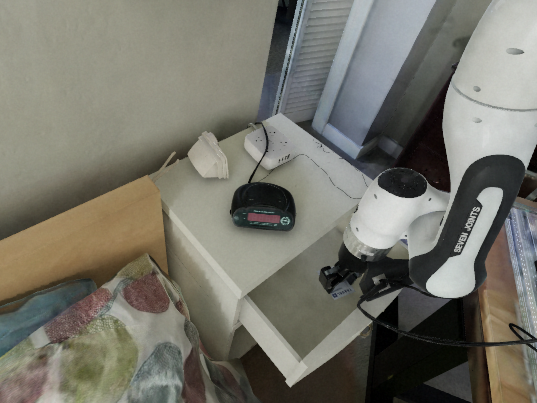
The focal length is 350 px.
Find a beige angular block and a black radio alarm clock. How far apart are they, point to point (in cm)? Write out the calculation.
Beige angular block: pixel (210, 157), depth ≈ 80.0 cm
Black radio alarm clock: pixel (261, 196), depth ≈ 74.3 cm
Gap in the image plane ≈ 14.2 cm
Depth gap = 80.0 - 74.3 = 5.7 cm
Total distance = √(gap in the image plane² + depth gap²) = √(14.2² + 5.7²) = 15.3 cm
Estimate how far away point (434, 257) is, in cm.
49.9
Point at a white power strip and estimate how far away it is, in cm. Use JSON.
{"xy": [284, 147], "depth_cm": 87.1}
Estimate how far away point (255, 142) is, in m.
0.874
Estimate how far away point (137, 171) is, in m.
0.867
